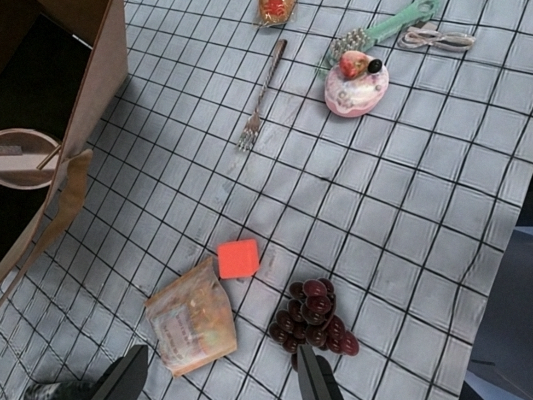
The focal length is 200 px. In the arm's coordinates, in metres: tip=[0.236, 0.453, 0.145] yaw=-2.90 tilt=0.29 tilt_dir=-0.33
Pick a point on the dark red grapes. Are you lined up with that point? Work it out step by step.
Dark red grapes: at (318, 298)
Going straight down, the gripper lands at: (264, 288)
Offset right in the image ≈ 0.060 m
Offset up in the image ≈ 0.005 m (measured in the arm's xy plane; from this camera angle, the point appears below the landing spot)
Image right, in the arm's axes = (cos(yaw), sin(yaw)) = (cos(-2.90), sin(-2.90)) = (-0.971, -0.239)
Image up, in the arm's axes = (-sin(yaw), cos(yaw)) = (0.239, -0.971)
Move = offset right × image right + offset up × image up = 0.060 × (-0.971, -0.239) + 0.005 × (0.239, -0.971) = (-0.057, -0.019) m
New position = tip + move = (0.236, 0.453) + (-0.057, -0.019) = (0.179, 0.434) m
Length of the move = √((-0.057)² + (-0.019)²) = 0.060 m
Lined up (within 0.02 m)? 0.060 ≥ 0.02, so no
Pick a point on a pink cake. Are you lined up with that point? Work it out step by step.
Pink cake: at (343, 85)
Going straight down, the gripper lands at: (264, 288)
Offset right in the image ≈ 0.100 m
Offset up in the image ≈ 0.227 m
Image right, in the arm's axes = (cos(yaw), sin(yaw)) = (cos(-2.90), sin(-2.90)) = (-0.971, -0.239)
Image up, in the arm's axes = (-sin(yaw), cos(yaw)) = (0.239, -0.971)
Move = offset right × image right + offset up × image up = 0.100 × (-0.971, -0.239) + 0.227 × (0.239, -0.971) = (-0.043, -0.244) m
New position = tip + move = (0.236, 0.453) + (-0.043, -0.244) = (0.193, 0.209) m
Length of the move = √((-0.043)² + (-0.244)²) = 0.248 m
Lined up (within 0.02 m)? 0.248 ≥ 0.02, so no
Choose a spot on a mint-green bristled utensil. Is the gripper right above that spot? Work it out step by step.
Mint-green bristled utensil: at (428, 8)
Going straight down, the gripper lands at: (264, 288)
Offset right in the image ≈ 0.214 m
Offset up in the image ≈ 0.338 m
Image right, in the arm's axes = (cos(yaw), sin(yaw)) = (cos(-2.90), sin(-2.90)) = (-0.971, -0.239)
Image up, in the arm's axes = (-sin(yaw), cos(yaw)) = (0.239, -0.971)
Move = offset right × image right + offset up × image up = 0.214 × (-0.971, -0.239) + 0.338 × (0.239, -0.971) = (-0.127, -0.379) m
New position = tip + move = (0.236, 0.453) + (-0.127, -0.379) = (0.109, 0.074) m
Length of the move = √((-0.127)² + (-0.379)²) = 0.400 m
Lined up (within 0.02 m)? 0.400 ≥ 0.02, so no
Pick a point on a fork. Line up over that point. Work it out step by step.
Fork: at (253, 120)
Going straight down, the gripper lands at: (264, 288)
Offset right in the image ≈ -0.012 m
Offset up in the image ≈ 0.216 m
Image right, in the arm's axes = (cos(yaw), sin(yaw)) = (cos(-2.90), sin(-2.90)) = (-0.971, -0.239)
Image up, in the arm's axes = (-sin(yaw), cos(yaw)) = (0.239, -0.971)
Move = offset right × image right + offset up × image up = -0.012 × (-0.971, -0.239) + 0.216 × (0.239, -0.971) = (0.063, -0.207) m
New position = tip + move = (0.236, 0.453) + (0.063, -0.207) = (0.299, 0.246) m
Length of the move = √(0.063² + (-0.207)²) = 0.216 m
Lined up already (within 0.02 m)? 0.216 ≥ 0.02, so no
